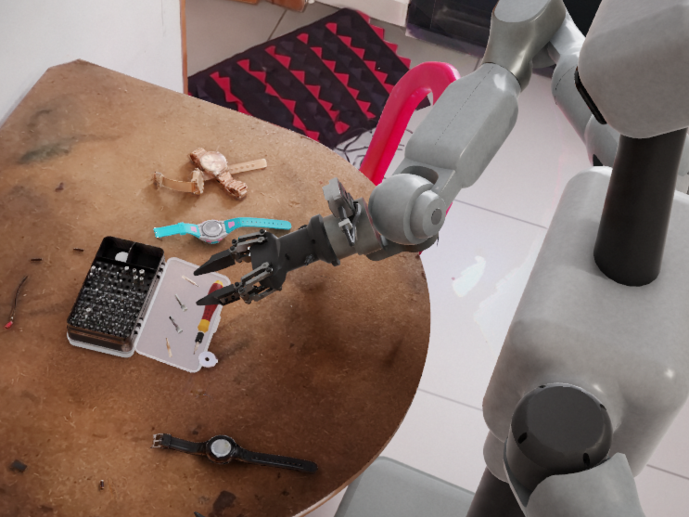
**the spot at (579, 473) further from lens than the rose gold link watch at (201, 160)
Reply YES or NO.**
NO

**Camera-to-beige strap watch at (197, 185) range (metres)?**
Around 1.75 m

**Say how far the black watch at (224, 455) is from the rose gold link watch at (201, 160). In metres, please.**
Around 0.51 m

